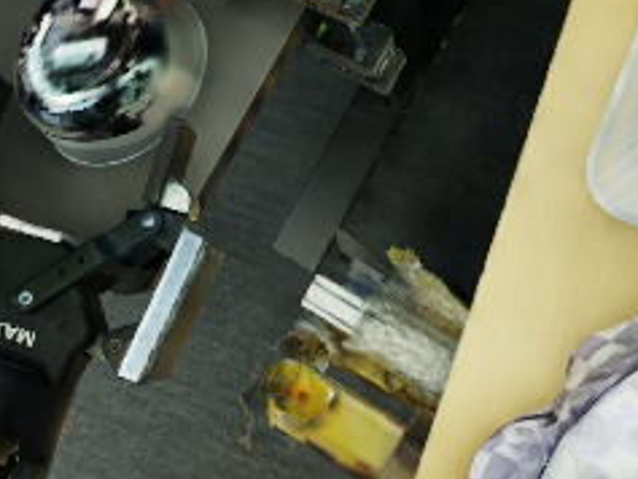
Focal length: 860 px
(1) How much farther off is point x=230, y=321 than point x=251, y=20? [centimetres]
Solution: about 85.5 cm
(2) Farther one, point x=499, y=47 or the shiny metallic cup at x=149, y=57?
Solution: point x=499, y=47
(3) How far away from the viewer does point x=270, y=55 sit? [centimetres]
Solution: about 38.5 cm
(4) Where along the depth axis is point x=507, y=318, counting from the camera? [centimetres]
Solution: about 46.0 cm
